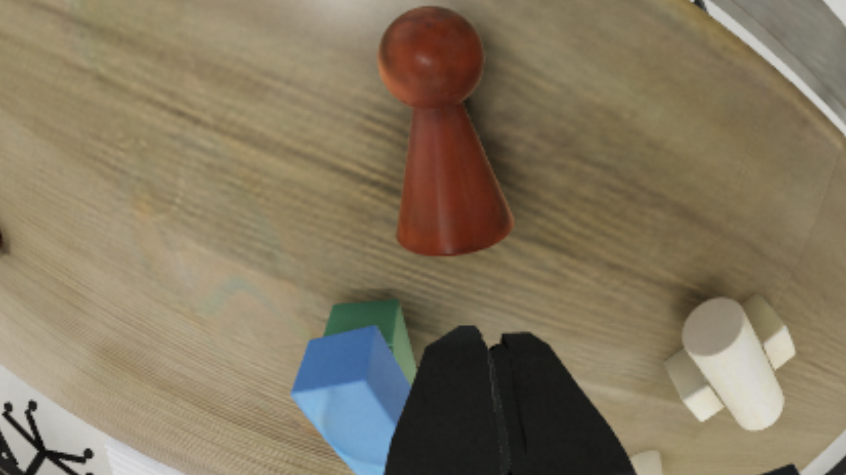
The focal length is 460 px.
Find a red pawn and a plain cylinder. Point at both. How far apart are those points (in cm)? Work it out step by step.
Red pawn: pixel (431, 82), depth ≈ 12.1 cm
Plain cylinder: pixel (707, 336), depth ≈ 15.8 cm
Difference across the image ≈ 14.2 cm
Depth difference = 15.8 - 12.1 = 3.7 cm
Distance = √(difference across the image² + depth difference²) = √(14.2² + 3.7²) = 14.7 cm
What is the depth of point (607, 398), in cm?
21.6
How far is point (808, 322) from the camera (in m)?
0.200
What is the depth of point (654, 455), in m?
0.236
